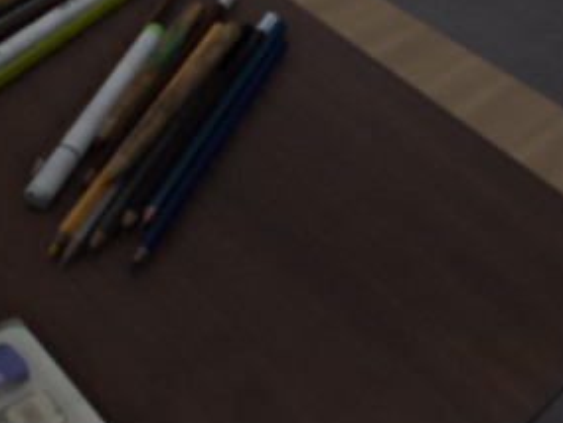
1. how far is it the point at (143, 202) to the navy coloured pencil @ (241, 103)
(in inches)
The Euclidean distance from the point at (143, 202) to the navy coloured pencil @ (241, 103) measures 3.0 inches.
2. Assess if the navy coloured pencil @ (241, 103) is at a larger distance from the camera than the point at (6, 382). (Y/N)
Y
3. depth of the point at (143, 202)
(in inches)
The range from the camera to the point at (143, 202) is 14.2 inches.
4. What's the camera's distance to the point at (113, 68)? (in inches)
The camera is separated from the point at (113, 68) by 16.3 inches.
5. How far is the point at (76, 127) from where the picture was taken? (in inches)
Looking through the camera, the point at (76, 127) is about 15.0 inches away.
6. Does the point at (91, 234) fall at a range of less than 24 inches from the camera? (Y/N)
Y
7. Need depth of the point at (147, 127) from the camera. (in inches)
The point at (147, 127) lies at roughly 14.8 inches from the camera.
